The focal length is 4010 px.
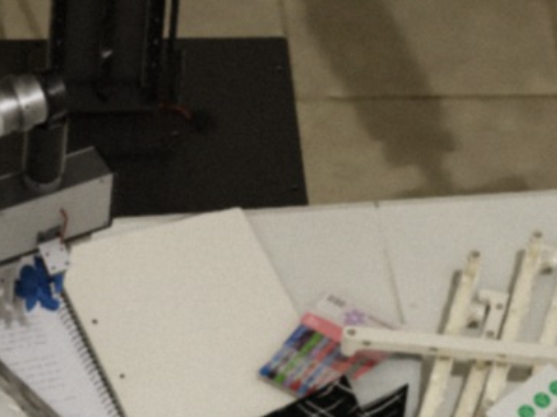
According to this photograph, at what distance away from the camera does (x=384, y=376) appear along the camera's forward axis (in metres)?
4.255

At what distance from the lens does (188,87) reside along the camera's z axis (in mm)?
5117

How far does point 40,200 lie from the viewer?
409.3cm

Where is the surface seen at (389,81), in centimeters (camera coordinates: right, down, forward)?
(15.7, -18.1, 568.3)

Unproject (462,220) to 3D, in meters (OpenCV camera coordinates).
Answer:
(0.204, 0.013, 4.451)

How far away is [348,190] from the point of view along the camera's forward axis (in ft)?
18.154

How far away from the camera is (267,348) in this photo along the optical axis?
4298 millimetres

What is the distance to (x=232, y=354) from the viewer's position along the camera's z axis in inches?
168.84

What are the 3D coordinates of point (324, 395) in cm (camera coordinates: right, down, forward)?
(4.8, 19.6, 422.1)

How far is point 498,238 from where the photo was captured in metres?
4.437

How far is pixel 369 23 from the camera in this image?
18.895 ft

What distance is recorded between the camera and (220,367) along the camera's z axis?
427.4 centimetres
